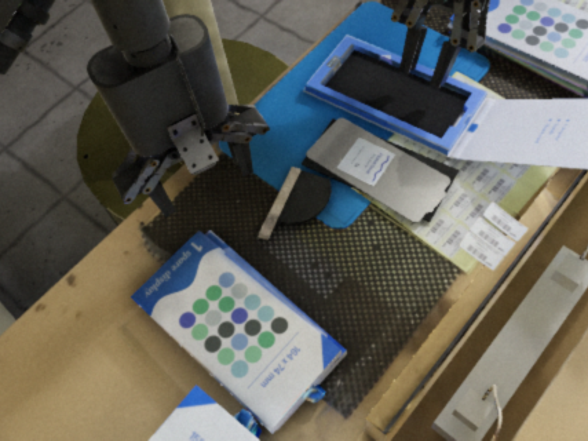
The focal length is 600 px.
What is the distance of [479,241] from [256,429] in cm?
28.7

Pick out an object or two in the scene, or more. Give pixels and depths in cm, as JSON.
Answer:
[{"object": "glossy grey rectangular sheet", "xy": [408, 188], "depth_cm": 70.3}, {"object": "small barcode labels", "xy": [500, 244], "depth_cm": 60.4}, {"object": "white alcohol swab packet", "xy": [372, 157], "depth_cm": 72.7}]

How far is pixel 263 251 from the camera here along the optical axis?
695mm

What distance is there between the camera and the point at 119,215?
1.335 meters

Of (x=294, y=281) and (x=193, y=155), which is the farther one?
(x=294, y=281)

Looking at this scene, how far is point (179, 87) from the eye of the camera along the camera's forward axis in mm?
486

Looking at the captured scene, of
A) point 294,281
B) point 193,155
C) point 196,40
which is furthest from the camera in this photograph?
point 294,281

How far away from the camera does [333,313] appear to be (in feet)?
2.134

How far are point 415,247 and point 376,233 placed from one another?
46 millimetres

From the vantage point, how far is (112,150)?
1.423 m

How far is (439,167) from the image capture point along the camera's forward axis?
715 mm

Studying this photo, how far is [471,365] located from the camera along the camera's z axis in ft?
2.391

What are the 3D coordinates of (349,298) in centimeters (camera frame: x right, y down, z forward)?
(6.0, 8.5, 65.7)

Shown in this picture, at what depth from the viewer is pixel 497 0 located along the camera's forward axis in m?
0.804

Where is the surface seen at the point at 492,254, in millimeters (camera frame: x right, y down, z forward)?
(198, 34, 600)

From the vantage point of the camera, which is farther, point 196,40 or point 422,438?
point 422,438

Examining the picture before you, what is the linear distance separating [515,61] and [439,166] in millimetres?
191

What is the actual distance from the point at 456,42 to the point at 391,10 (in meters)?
0.205
